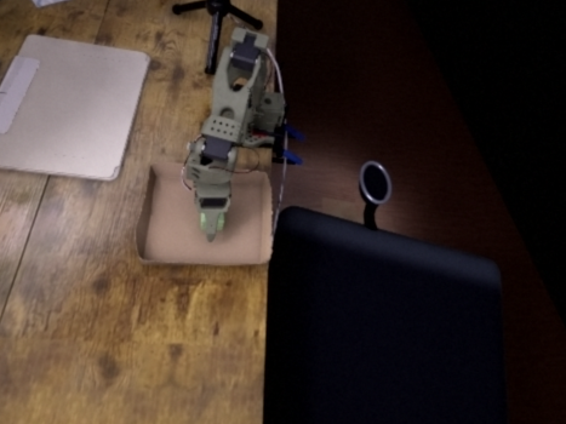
What depth does the camera see the chair near [364, 322] at? [m] 0.91 meters.
Can you tell how far the spot at pixel [564, 155] is from the camera? [m] 1.38 meters.
Give the depth of the stand near [222, 6] relative to the camera. [m] 0.88 meters.
What's the z-distance of the light grey slab near [57, 103] from the camera? [m] 0.83 meters.
